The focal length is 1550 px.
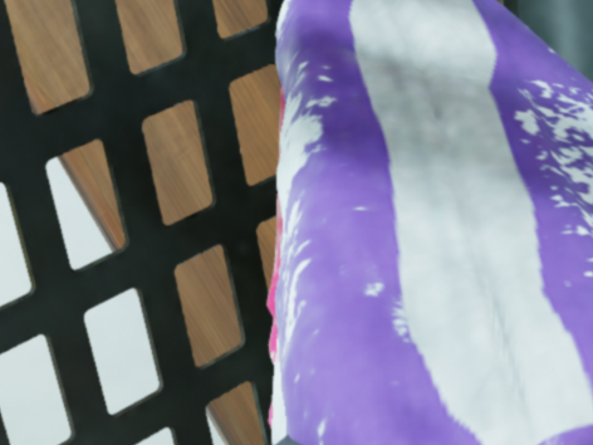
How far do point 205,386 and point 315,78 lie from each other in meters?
0.15

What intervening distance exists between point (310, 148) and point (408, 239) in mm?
26

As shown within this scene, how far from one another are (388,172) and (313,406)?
0.04 m

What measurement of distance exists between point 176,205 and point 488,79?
404mm

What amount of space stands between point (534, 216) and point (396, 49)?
0.171 ft

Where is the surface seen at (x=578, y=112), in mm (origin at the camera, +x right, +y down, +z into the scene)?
(38, -15, 207)

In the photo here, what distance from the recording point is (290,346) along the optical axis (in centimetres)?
16.4

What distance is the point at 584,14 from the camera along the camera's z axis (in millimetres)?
383

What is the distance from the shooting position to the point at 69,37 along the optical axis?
0.61m

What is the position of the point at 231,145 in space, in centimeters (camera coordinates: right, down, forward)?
(-1.4, -1.7, 33.4)

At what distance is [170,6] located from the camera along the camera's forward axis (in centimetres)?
55.5

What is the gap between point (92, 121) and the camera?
0.31 m

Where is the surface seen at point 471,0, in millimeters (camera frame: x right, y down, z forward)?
(26, -33, 229)

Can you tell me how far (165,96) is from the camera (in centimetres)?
32.0

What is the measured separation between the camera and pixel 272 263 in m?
0.58

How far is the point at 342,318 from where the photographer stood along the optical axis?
0.16 m

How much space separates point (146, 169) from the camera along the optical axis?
0.32 meters
